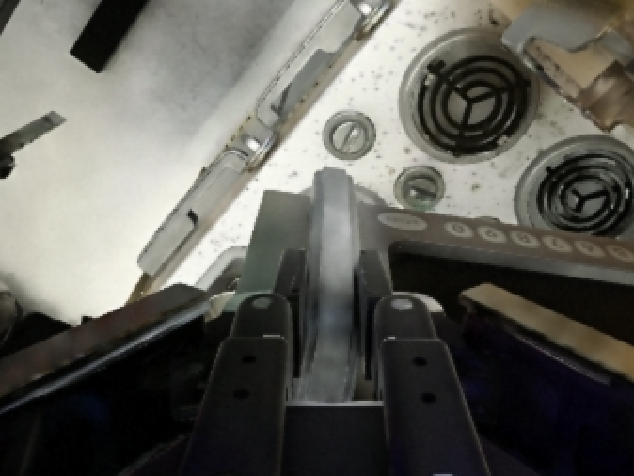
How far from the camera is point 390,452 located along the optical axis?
0.230ft

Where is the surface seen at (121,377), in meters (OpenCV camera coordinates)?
(-0.036, 0.024, 0.100)

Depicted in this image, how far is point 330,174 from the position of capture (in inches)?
8.19

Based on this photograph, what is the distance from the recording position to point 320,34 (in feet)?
1.854

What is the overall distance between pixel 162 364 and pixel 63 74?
1121mm

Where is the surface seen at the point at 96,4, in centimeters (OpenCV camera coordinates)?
(-43.4, -47.2, 95.7)

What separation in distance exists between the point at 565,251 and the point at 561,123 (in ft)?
0.966

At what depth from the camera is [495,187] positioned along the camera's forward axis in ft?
1.721

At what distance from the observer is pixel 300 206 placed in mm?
245

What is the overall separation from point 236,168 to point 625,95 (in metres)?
0.496

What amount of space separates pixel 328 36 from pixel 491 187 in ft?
0.831

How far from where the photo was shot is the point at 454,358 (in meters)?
0.109

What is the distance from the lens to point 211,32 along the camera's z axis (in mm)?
979

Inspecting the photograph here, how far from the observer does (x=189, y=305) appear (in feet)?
0.367

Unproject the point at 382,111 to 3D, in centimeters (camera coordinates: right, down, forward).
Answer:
(6.7, -12.9, 48.3)

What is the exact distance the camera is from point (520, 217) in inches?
21.06
